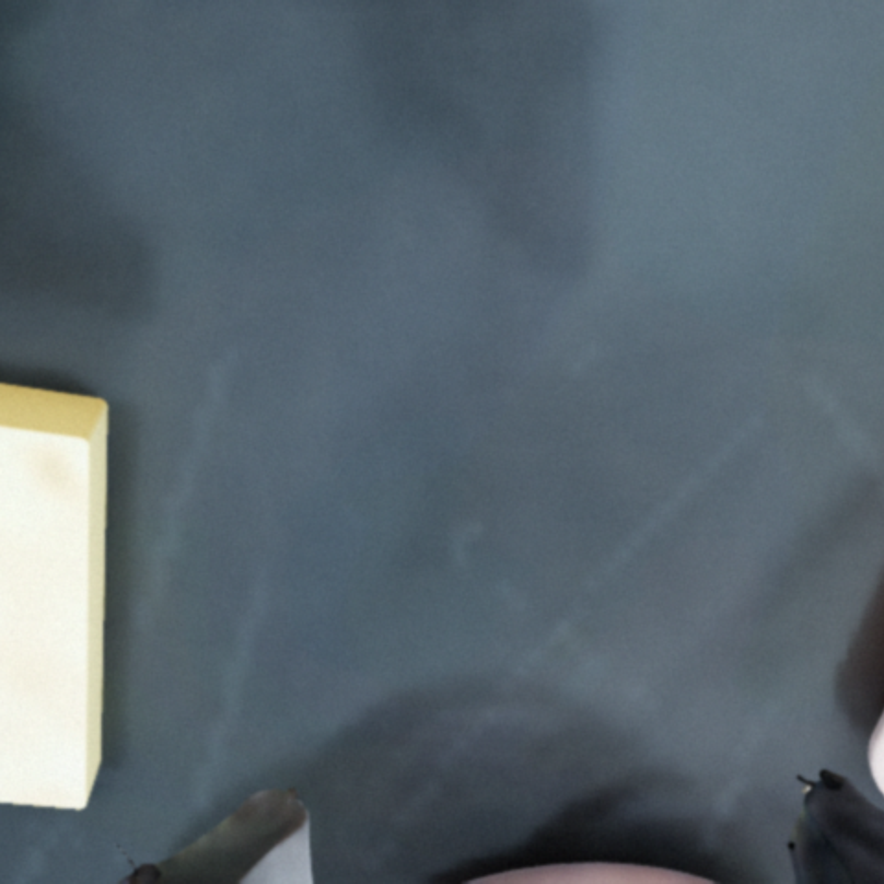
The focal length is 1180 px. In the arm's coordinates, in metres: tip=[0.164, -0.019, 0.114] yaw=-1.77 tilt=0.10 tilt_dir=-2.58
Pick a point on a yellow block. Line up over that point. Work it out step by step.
Yellow block: pixel (35, 558)
Going straight down, the gripper lands at: (528, 445)
Error right in the image ≈ -0.069 m
Error up in the image ≈ -0.009 m
Image right, in the arm's axes = (cos(yaw), sin(yaw)) = (cos(-1.77), sin(-1.77)) = (-0.198, -0.980)
Image up, in the arm's axes = (-sin(yaw), cos(yaw)) = (0.980, -0.198)
Move = error right × image right + error up × image up = -0.069 × (-0.198, -0.980) + (-0.009) × (0.980, -0.198) = (0.005, 0.069) m
Goal = tip + move = (0.164, -0.019) + (0.005, 0.069) = (0.169, 0.050) m
Distance to move = √(0.005² + 0.069²) = 0.069 m
Lined up before moving (within 0.02 m)? 0.069 ≥ 0.02, so no
